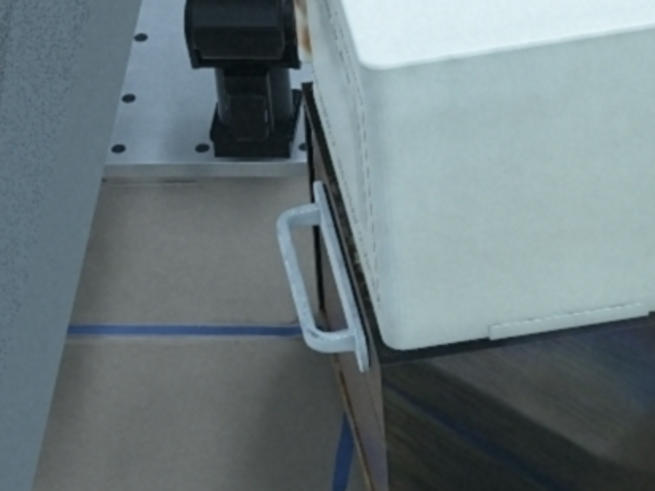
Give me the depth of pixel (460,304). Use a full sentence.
The depth at pixel (460,304) is 4.32 metres.

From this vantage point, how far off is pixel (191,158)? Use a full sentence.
The distance from the camera to pixel (191,158) is 4.87 metres.

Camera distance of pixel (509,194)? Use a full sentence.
Pixel (509,194) appears at a camera distance of 4.28 metres.

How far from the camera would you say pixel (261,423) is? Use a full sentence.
The depth at pixel (261,423) is 4.63 metres.

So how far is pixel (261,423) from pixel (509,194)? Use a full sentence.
The direct distance between pixel (261,423) and pixel (509,194) works out to 0.42 metres.

